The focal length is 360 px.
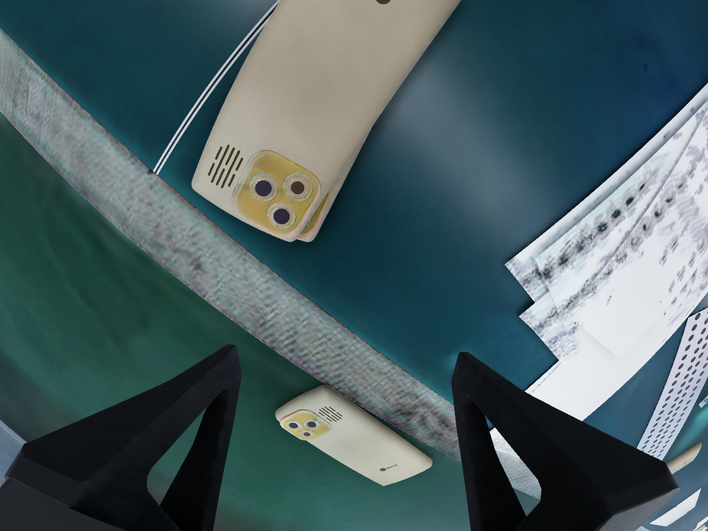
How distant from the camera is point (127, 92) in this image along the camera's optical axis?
137mm

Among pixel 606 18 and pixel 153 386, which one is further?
pixel 153 386

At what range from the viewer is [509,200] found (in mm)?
163

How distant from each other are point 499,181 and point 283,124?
0.102 metres

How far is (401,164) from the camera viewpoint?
0.156 meters

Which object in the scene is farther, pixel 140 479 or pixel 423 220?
pixel 423 220

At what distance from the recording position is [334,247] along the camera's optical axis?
176 millimetres

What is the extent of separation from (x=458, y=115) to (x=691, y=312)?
9.84 inches

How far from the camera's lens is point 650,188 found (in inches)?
5.87

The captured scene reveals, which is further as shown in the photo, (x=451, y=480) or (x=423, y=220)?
(x=451, y=480)

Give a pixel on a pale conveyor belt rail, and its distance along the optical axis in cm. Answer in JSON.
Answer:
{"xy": [345, 360], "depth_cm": 21.0}

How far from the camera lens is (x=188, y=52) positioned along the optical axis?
5.13 inches

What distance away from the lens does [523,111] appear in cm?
14.3

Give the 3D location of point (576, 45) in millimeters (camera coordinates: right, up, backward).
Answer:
(105, 104, -125)

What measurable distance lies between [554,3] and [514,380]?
0.225 metres

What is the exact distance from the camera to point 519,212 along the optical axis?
0.545 ft

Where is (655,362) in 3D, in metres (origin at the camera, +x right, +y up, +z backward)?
(0.255, -0.082, -0.223)

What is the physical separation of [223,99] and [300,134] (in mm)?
50
